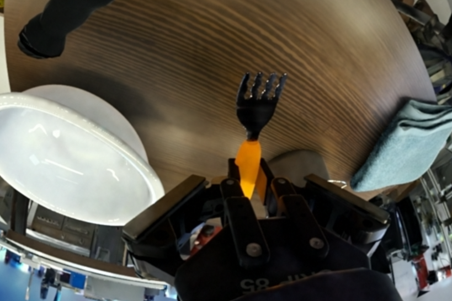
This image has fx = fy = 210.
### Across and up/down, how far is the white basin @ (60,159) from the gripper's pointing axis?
22.7 cm to the left, 1.7 cm down.

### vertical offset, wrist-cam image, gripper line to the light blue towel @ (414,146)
1.8 cm up.

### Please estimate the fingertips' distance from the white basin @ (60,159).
23.4 cm.

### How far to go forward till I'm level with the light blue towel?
1.9 cm.

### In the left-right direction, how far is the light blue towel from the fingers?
22.8 cm to the right.

